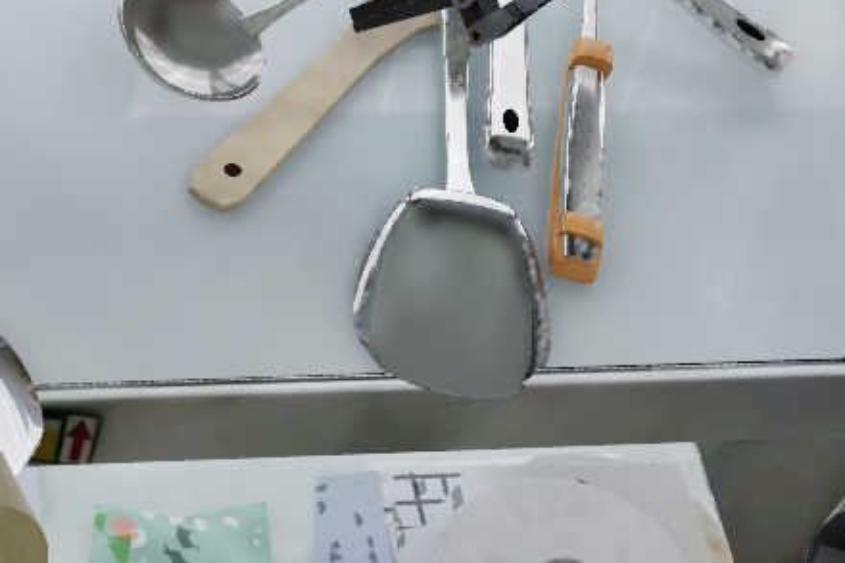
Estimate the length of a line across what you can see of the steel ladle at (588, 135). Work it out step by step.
Physical size ≈ 2.5 cm
Opposite edges: (556, 134), (606, 136)
Size in the image = √((606 - 556)² + (136 - 134)²) = 50 px
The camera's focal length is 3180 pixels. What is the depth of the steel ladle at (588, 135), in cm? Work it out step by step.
Distance = focal length × physical size / size in the image = 3180 × 2.5 / 50 = 159.0 cm
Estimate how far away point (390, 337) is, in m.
1.489
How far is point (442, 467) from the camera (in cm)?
204.8
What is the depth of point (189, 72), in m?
1.537
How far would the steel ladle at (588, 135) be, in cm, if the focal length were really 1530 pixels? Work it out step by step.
Distance = focal length × physical size / size in the image = 1530 × 2.5 / 50 = 76.5 cm
